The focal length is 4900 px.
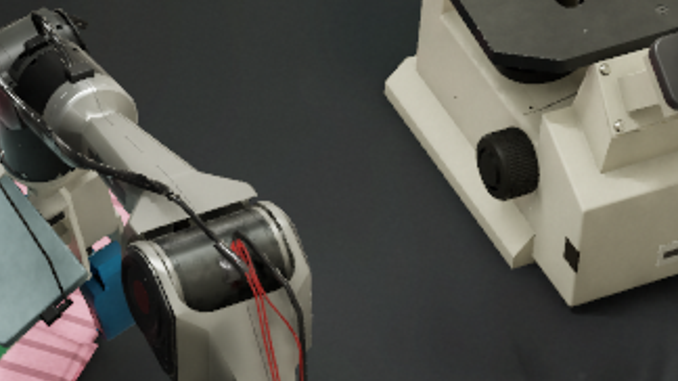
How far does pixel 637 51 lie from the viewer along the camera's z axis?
11.062ft

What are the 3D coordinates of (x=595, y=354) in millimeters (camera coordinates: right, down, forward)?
(179, 115, 3415)

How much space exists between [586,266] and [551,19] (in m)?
0.178

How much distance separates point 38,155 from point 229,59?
534 millimetres

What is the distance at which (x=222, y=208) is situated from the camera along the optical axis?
2.898 meters

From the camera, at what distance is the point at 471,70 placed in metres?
3.484

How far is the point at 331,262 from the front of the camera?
11.371 feet

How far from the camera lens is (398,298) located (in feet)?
11.298

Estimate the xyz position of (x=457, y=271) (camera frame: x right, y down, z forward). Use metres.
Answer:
(0.084, 0.057, 3.468)

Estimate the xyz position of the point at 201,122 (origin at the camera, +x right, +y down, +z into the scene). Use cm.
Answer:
(-10.0, -4.9, 356.5)

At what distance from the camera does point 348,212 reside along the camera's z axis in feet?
11.499

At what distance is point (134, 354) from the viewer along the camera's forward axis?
11.110ft

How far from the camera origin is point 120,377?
132.65 inches

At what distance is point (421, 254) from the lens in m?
3.478

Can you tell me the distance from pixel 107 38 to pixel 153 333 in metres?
0.794

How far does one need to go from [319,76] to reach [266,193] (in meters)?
0.134

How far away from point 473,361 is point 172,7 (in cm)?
42.1
